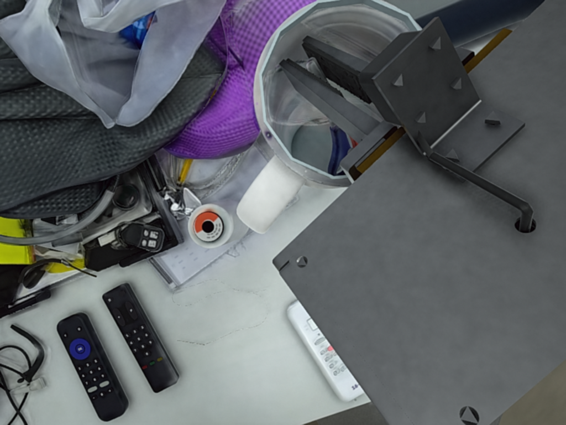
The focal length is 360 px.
Work out how far the slim black remote at pixel (x=152, y=351) is from the black key fob at pixel (x=130, y=233). (in cm)
15.3
Is the gap between the camera and the black key fob at pixel (x=130, y=233) smaller than 76 centimetres? Return a boolean.
True
camera to the slim black remote at pixel (x=152, y=351) longer than camera to point (x=70, y=79)? Return a boolean.
True
